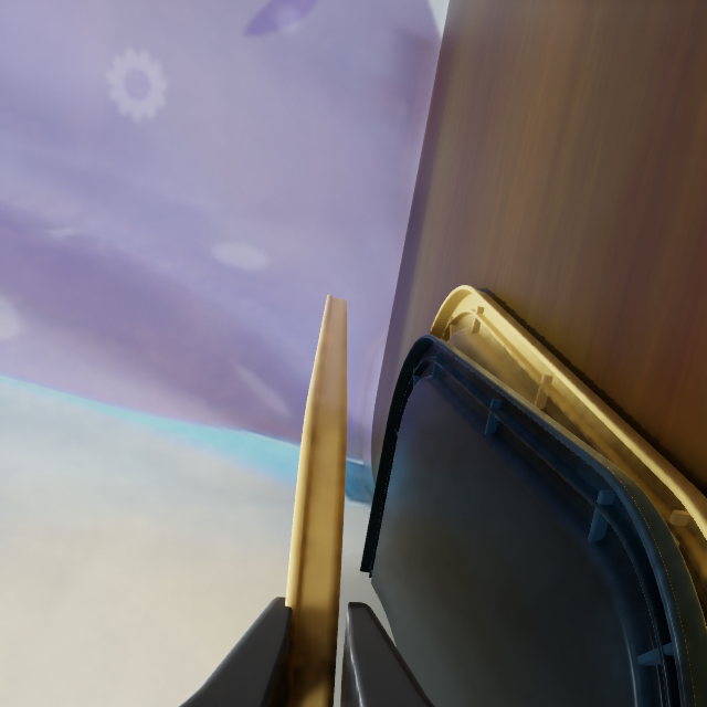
The spot at pixel column 441, row 49 and the yellow lid at column 316, row 640: which one is nearer to the camera?
(a) the spot at pixel column 441, row 49
(b) the yellow lid at column 316, row 640
b
Quick one: depth of the spot at pixel column 483, row 221?
(a) 104.5 cm
(b) 29.9 cm
(c) 55.9 cm
b
Camera distance of the spot at pixel column 505, row 276?
(a) 26.3 cm
(b) 18.5 cm
a
Quick one: depth of the spot at pixel column 326, row 354?
(a) 18.0 cm
(b) 33.5 cm
a
Can you tell how far the spot at pixel column 517, row 25 is from the camera?
(a) 13.6 cm
(b) 29.1 cm
b
Calculate the distance from the yellow lid at column 316, row 640 to the spot at pixel column 517, row 309.
(a) 16.5 cm
(b) 8.3 cm
(c) 11.7 cm
a
